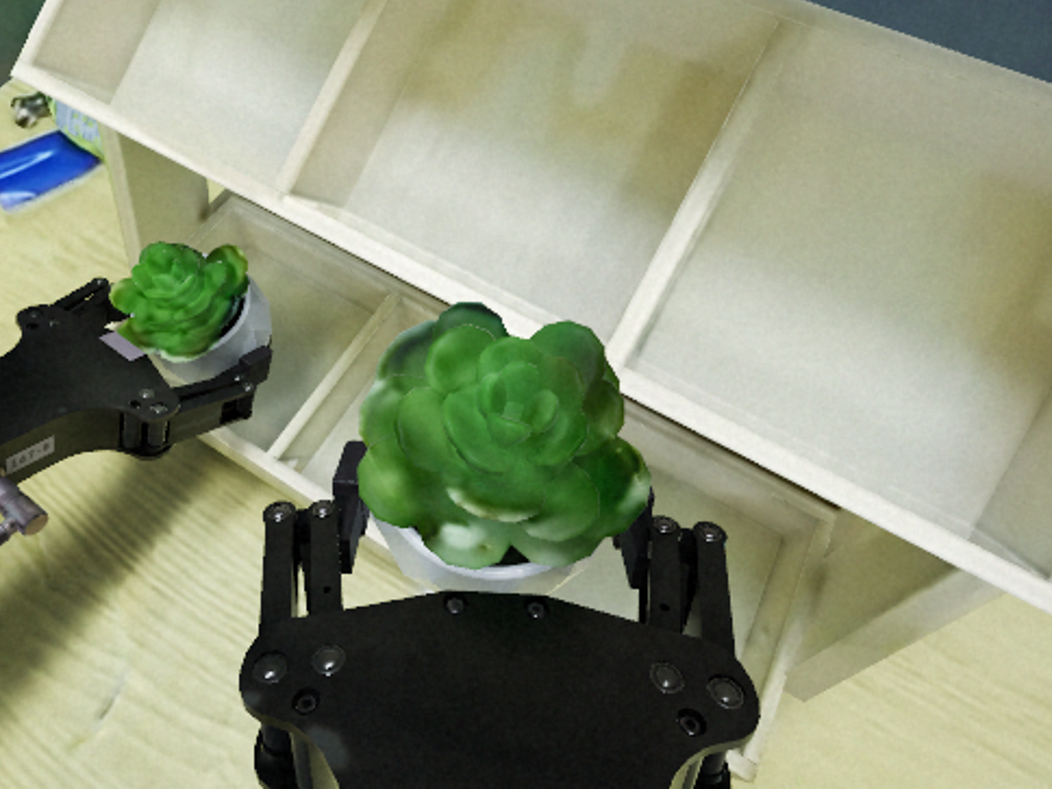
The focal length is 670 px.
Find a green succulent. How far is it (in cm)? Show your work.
Position in the image: (185, 292)
Edge pixels: (124, 337), (252, 276)
Size in pixels = sqrt((252 - 124)**2 + (337 - 276)**2) = 142 px
Real size ~ 6.5 cm
Depth = focal length * real size / size in pixels = 670 * 6.5 / 142 = 30.7 cm
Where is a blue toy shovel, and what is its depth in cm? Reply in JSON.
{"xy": [38, 183], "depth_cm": 49.6}
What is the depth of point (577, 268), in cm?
25.4
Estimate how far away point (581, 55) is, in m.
0.261
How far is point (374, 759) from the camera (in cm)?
10.4
